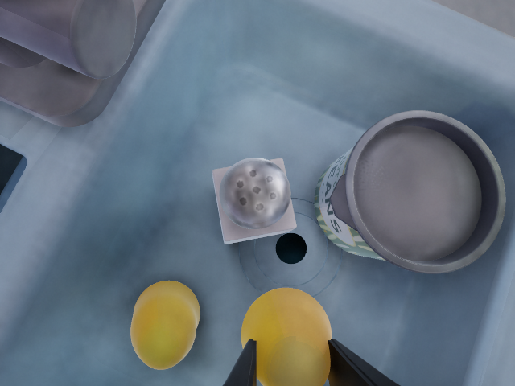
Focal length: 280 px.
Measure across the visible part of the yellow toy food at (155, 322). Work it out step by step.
True size: about 3.0 cm
Endpoints: (132, 317), (196, 332)
Size in the image = sqrt((196 - 132)^2 + (332 - 317)^2) = 66 px
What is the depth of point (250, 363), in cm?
7.8
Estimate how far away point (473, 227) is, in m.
0.119
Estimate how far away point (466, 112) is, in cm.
14.1
